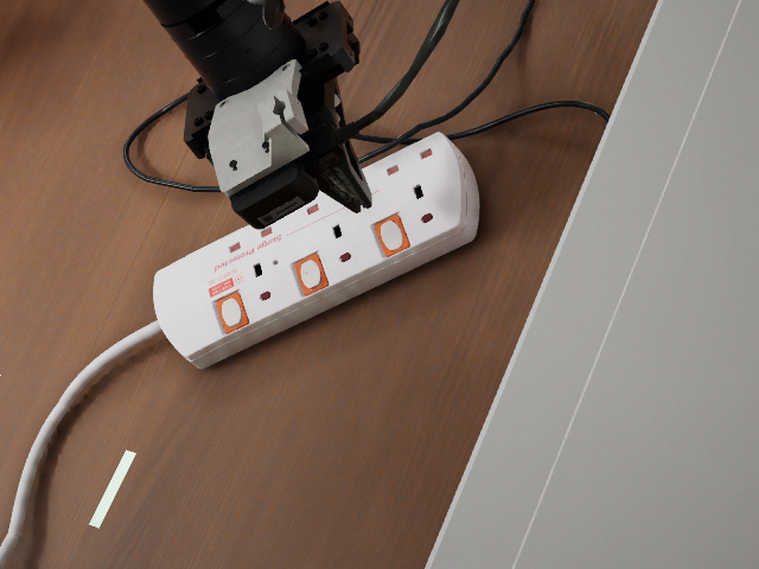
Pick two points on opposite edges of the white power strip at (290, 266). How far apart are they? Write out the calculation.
Actual size ≈ 21.1 cm
Edge pixels: (162, 330), (474, 176)
Size in the image = √((474 − 162)² + (330 − 176)²) = 348 px
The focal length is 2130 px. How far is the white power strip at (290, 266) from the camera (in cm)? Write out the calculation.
Distance = focal length × actual size ÷ size in the image = 2130 × 21.1 ÷ 348 = 129.1 cm
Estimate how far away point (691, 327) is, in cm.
71.9
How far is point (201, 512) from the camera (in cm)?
124.4
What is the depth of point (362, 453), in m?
1.21
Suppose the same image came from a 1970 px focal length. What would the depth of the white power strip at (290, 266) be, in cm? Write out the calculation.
Distance = focal length × actual size ÷ size in the image = 1970 × 21.1 ÷ 348 = 119.4 cm
